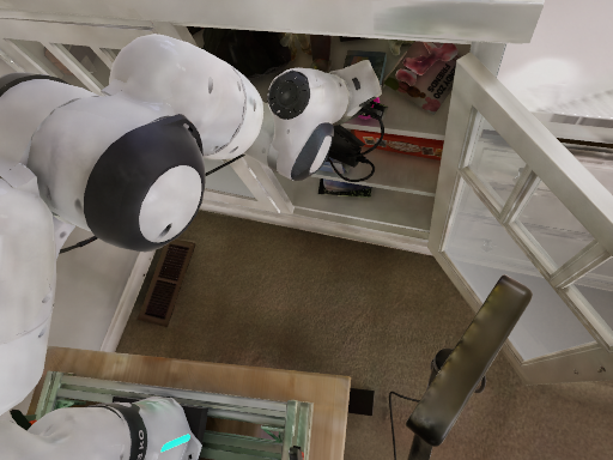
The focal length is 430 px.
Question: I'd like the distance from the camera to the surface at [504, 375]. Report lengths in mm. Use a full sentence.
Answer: The surface at [504, 375] lies at roughly 1329 millimeters from the camera.

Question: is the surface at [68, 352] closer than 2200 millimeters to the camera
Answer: Yes.

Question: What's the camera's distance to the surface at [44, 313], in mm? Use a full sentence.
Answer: Measured from the camera, the surface at [44, 313] is 351 millimeters away.

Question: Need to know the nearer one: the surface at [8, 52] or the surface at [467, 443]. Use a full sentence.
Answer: Comparing the surface at [8, 52] and the surface at [467, 443], the smaller distance from the camera belongs to the surface at [8, 52].

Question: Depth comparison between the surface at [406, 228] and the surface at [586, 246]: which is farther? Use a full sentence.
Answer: Of the surface at [406, 228] and the surface at [586, 246], the one sitting further away is the surface at [406, 228].

